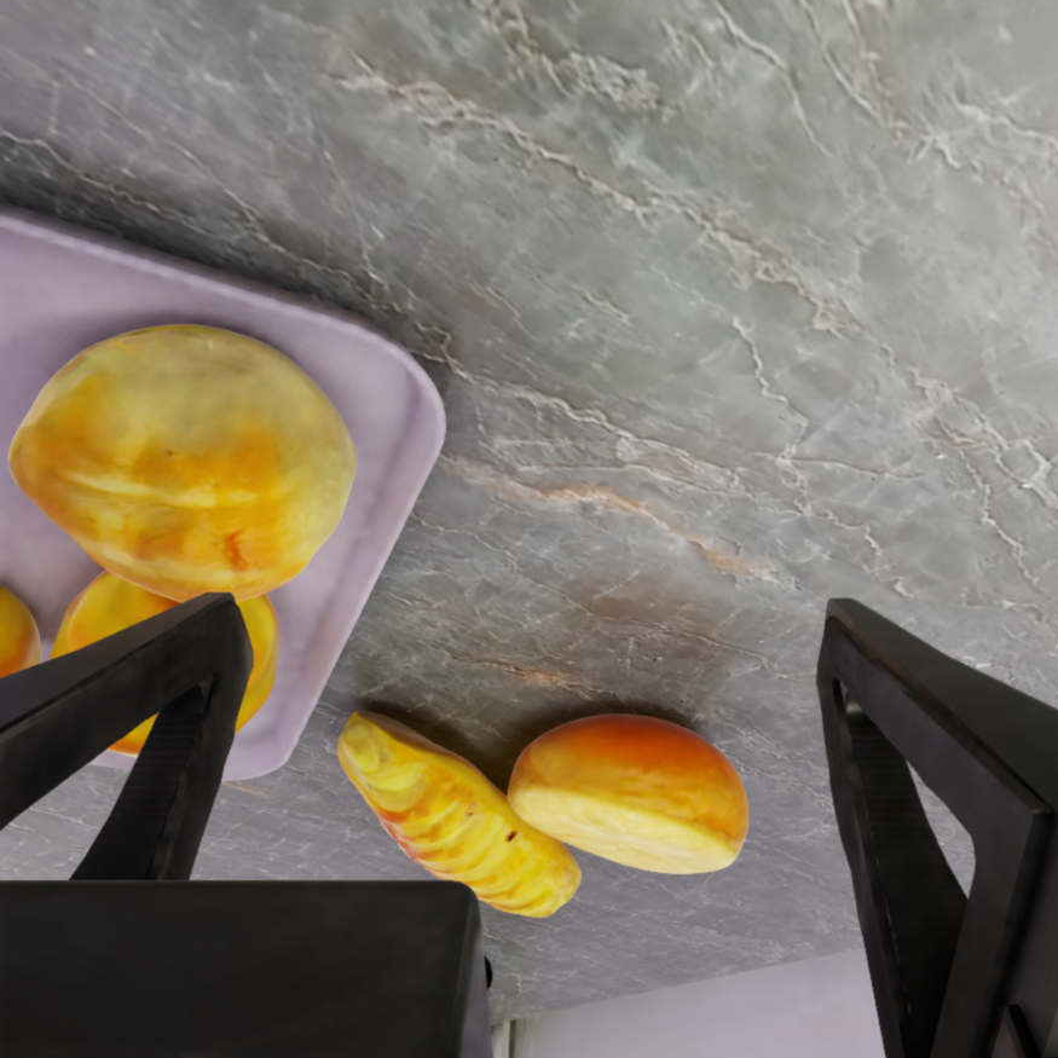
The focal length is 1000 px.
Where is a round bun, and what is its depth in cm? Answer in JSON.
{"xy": [648, 786], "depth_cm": 36.9}
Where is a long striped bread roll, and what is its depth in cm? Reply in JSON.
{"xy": [446, 817], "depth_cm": 37.7}
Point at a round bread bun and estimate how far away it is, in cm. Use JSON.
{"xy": [157, 425], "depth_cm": 23.0}
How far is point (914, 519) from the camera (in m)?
0.328
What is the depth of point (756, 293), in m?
0.256
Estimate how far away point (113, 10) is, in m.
0.199
